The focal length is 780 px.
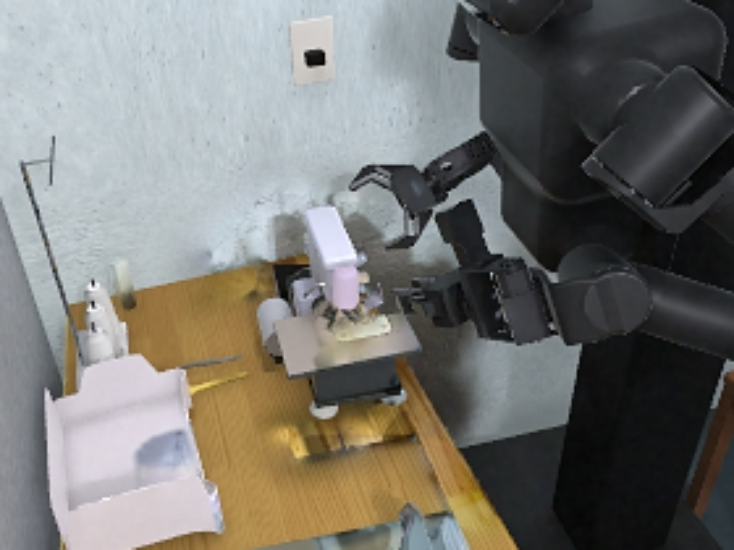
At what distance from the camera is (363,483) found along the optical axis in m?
1.079

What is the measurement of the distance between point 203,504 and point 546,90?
2.125 ft

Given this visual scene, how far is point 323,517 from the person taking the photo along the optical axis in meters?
1.035

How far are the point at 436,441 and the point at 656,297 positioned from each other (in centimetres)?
37.8

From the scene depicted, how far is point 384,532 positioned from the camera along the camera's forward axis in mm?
1014

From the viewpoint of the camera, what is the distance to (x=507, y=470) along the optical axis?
5.971ft

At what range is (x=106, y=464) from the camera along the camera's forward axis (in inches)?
41.82

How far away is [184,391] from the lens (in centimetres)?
114.2

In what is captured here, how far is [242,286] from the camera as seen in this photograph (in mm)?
1433

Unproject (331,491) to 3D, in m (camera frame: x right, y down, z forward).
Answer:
(-0.053, 0.292, 1.068)

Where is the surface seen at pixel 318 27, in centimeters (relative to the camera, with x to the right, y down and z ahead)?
(-8.4, -40.5, 126.9)

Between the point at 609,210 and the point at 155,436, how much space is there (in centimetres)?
69.8

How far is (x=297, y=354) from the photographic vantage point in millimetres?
1128
